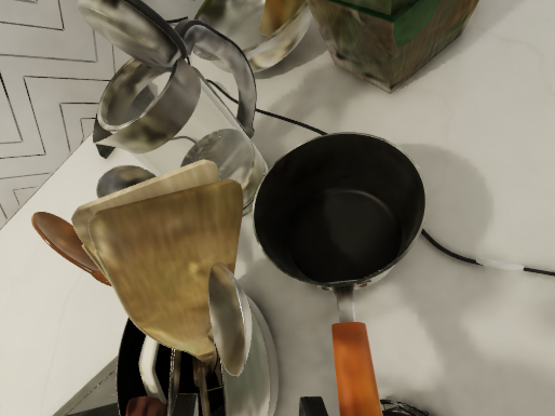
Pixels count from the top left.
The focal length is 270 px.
the metal ladle side-to-side offset from the jaws ... left by 0.5 inches
fingertips to the potted plant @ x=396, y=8 ... right by 6.8 inches, up by 10.6 inches, forward by 10.0 inches
sideways and up-down end effector shift to the small pot @ x=339, y=220 ... right by 5.4 inches, up by 0.9 inches
horizontal and vertical gripper correction for the wooden spatula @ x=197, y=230 ... left by 1.2 inches, up by 2.0 inches
pixel x=305, y=156 alignment move from the gripper's centerline ... right by 3.1 inches, up by 4.3 inches
